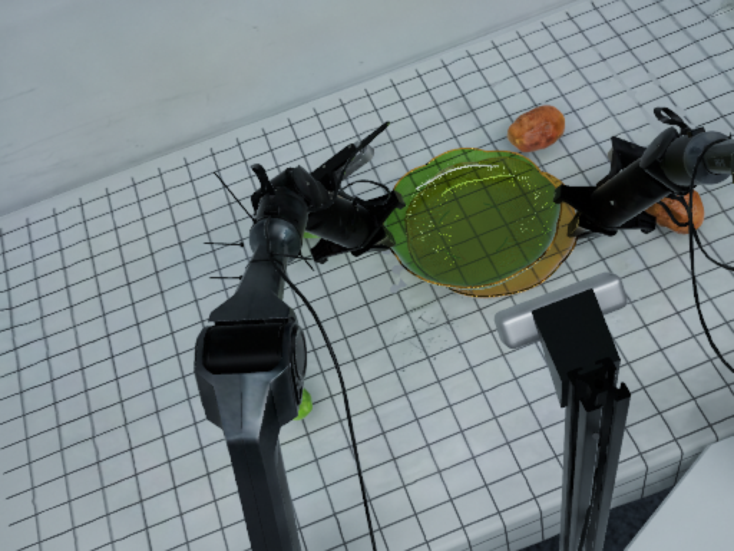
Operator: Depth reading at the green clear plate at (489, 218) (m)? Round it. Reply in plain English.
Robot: The depth of the green clear plate at (489, 218) is 1.2 m.
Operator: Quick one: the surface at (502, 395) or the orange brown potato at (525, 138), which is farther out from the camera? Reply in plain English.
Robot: When the orange brown potato at (525, 138) and the surface at (502, 395) are compared by camera distance, the farther is the orange brown potato at (525, 138).
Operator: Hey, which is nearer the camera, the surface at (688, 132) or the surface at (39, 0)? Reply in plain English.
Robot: Comparing the surface at (688, 132) with the surface at (39, 0), the nearer to the camera is the surface at (688, 132).
